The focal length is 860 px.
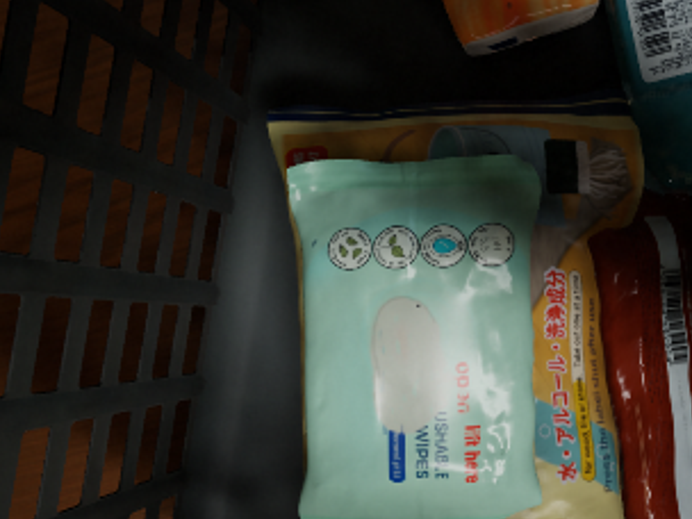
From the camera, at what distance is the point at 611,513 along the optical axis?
0.294m

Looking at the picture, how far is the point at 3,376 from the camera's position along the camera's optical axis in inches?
15.68

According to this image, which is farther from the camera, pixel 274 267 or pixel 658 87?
pixel 274 267

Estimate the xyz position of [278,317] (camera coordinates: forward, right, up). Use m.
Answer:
(0.350, -0.027, -0.023)

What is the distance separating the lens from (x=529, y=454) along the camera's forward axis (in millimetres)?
278

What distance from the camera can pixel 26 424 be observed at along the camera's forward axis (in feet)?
0.763

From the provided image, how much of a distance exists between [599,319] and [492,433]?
0.062 meters

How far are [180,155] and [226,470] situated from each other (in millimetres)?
131

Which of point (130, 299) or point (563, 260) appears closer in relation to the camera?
point (130, 299)

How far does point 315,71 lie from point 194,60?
71 mm

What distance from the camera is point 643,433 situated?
293mm

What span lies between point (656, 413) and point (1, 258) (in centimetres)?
21.4

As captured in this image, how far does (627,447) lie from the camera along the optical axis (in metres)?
0.295

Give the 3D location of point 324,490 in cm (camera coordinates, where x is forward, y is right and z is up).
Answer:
(28.7, -0.7, -7.7)

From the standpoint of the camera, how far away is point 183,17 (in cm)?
39.5

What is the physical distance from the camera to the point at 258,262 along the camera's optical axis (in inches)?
13.87

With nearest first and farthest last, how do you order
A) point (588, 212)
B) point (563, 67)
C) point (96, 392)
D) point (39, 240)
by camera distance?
point (39, 240)
point (96, 392)
point (588, 212)
point (563, 67)

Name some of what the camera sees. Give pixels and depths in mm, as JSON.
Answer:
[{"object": "red snack bar", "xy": [665, 467], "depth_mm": 295}, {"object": "light teal tissue pack", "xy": [369, 237], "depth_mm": 276}]
